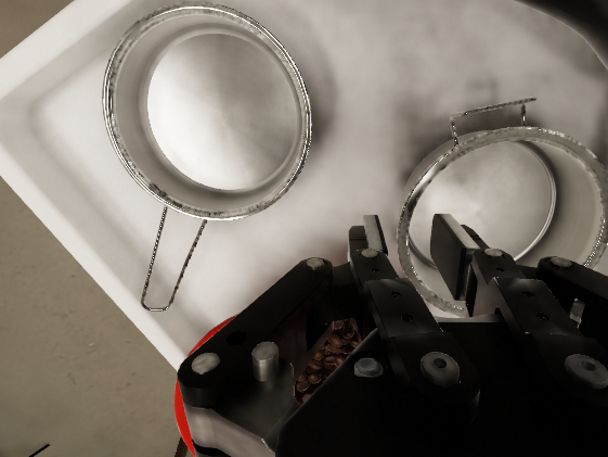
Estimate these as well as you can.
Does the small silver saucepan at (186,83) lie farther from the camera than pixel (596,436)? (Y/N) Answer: Y
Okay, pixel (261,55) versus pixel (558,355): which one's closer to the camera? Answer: Pixel (558,355) is nearer.
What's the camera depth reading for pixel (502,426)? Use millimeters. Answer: 63 millimetres from the camera.
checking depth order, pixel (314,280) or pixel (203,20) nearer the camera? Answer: Pixel (314,280) sits closer.
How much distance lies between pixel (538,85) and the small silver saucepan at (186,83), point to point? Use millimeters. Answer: Around 177 millimetres.
